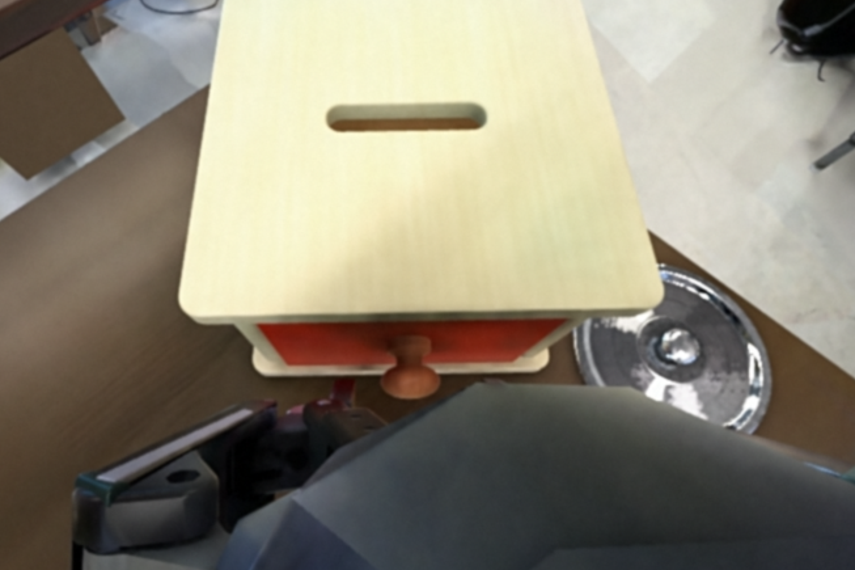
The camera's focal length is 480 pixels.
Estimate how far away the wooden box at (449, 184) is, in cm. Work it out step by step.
Physical span ≈ 14.7 cm
Endpoints: (195, 188), (633, 182)
Apparent span = √((633 - 195)² + (188 - 182)²) = 438 px
Depth = focal length · physical span / apparent span = 480 · 14.7 / 438 = 16.1 cm
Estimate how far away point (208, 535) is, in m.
0.081
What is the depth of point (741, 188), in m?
1.119
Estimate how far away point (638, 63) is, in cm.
127.6
